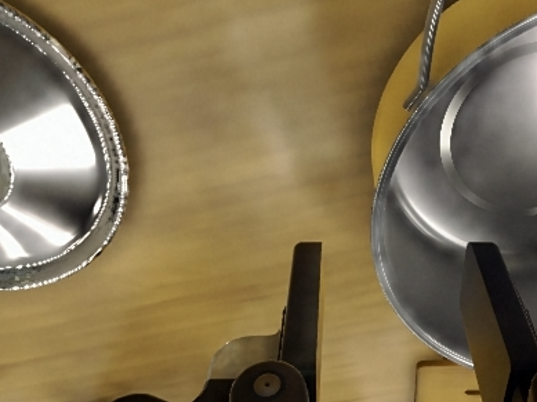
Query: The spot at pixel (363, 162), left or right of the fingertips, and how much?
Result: 0.2 inches to the left
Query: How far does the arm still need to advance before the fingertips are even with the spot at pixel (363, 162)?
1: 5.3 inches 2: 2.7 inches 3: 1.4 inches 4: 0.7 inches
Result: 2: 2.7 inches
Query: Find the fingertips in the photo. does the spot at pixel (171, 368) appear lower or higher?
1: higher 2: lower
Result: 2: lower
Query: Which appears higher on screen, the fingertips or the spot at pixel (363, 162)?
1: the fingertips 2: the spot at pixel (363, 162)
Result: 2: the spot at pixel (363, 162)
